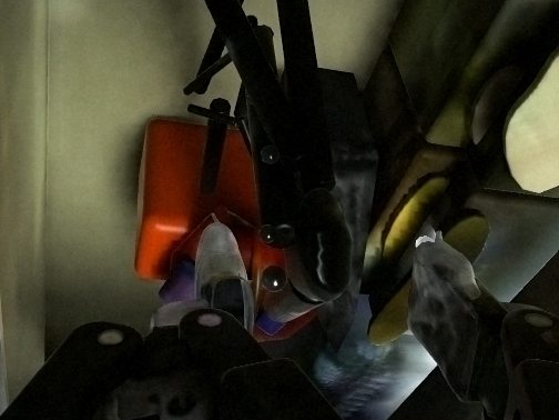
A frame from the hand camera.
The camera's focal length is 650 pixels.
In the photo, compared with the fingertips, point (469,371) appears lower.
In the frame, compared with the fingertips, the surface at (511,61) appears higher.
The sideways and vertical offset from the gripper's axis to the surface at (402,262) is 8.9 cm right and 8.4 cm down.
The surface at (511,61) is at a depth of 28.9 cm.
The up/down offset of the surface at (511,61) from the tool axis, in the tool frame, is 3.5 cm up.
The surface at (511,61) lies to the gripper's right.
